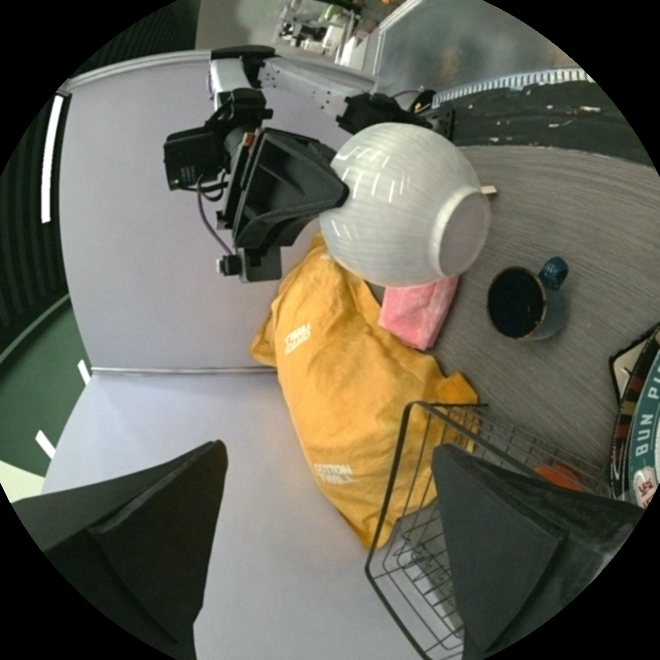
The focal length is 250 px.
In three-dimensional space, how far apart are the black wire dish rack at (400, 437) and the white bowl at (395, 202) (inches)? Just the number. 10.2
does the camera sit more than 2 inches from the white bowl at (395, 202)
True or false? True.
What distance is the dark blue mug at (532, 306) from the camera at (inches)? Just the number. 8.3
